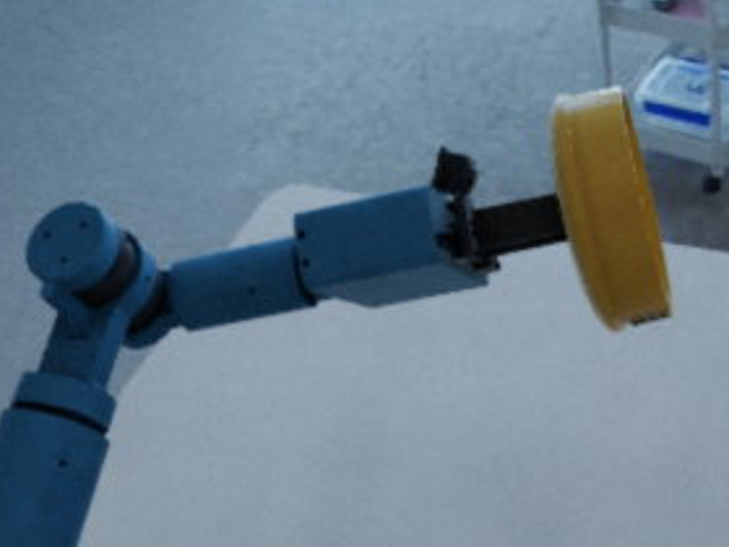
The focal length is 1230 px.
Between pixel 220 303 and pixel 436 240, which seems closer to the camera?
pixel 436 240

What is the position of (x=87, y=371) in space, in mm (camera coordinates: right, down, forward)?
(-169, 59, 749)

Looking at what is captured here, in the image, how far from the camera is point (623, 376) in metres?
1.142

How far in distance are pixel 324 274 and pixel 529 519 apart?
43.0cm

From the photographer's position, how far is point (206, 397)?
1.234 m

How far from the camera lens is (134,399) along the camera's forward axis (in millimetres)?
1252

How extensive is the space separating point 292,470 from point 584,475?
0.887ft

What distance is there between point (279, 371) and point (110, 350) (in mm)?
481

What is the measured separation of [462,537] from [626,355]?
0.247 m

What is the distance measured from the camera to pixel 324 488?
44.12 inches

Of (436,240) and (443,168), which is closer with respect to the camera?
(436,240)

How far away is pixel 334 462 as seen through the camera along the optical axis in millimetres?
1140

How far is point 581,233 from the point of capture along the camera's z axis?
0.671 metres

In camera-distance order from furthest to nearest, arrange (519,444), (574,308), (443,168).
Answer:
(574,308) → (519,444) → (443,168)

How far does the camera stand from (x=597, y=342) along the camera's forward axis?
3.866 ft

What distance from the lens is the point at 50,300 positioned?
0.739 m

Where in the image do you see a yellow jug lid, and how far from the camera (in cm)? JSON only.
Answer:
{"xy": [607, 181], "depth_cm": 67.0}

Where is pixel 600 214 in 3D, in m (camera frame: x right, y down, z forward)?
(0.129, -0.032, 0.671)
